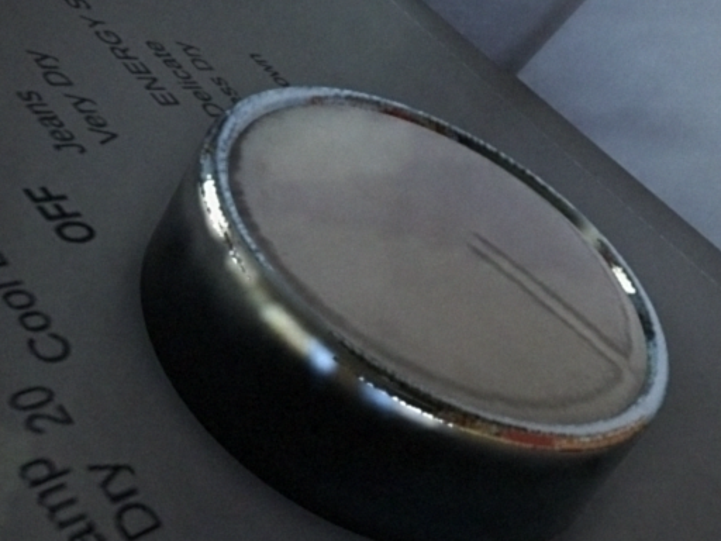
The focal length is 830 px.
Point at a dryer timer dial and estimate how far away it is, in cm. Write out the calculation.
Position in the image: (435, 264)
Edge pixels: (179, 181), (614, 471)
Apparent size = √((614 − 179)² + (471 − 181)²) = 523 px
Real size ≈ 5.8 cm
Distance from the camera = focal length × real size ÷ apparent size = 830 × 5.8 ÷ 523 = 9.2 cm
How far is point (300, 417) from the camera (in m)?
0.082
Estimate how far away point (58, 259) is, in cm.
9.6
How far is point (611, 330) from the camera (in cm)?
11.1
